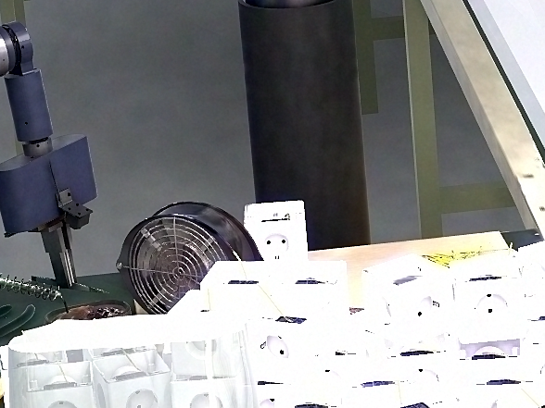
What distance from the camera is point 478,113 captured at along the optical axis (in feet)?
15.522

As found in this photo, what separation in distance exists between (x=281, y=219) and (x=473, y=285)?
0.566 metres

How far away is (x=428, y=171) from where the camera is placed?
19.392 feet

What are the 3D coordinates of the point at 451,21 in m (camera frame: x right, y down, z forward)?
(0.290, -0.295, 5.129)

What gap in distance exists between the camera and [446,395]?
137.02 inches

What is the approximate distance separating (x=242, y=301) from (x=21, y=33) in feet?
1.793

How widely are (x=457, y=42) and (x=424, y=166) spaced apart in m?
0.909

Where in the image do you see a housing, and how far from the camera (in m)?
(500,288), 3.582 m

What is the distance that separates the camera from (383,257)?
4111 mm

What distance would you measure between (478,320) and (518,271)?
0.239ft

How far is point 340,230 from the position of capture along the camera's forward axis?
4435 mm

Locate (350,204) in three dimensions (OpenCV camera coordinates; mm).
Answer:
(109, 0, 4435)

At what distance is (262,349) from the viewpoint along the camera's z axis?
354.0cm

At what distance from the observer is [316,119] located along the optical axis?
4.374 meters

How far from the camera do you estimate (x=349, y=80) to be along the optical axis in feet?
14.409
